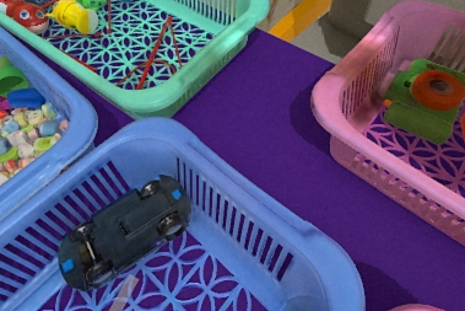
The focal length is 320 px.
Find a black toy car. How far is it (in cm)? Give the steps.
Pixel: (85, 259)
Endpoints: (105, 206), (141, 260)
Apparent size = √((141 − 105)² + (260 − 206)²) = 65 px
Actual size ≈ 3.3 cm
Depth = focal length × actual size ÷ apparent size = 320 × 3.3 ÷ 65 = 16.2 cm
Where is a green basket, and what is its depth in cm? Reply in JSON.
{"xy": [174, 90], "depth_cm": 17.5}
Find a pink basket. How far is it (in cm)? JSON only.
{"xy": [418, 38], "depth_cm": 22.2}
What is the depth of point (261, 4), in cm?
21.9
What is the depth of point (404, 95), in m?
0.201
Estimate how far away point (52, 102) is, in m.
0.214
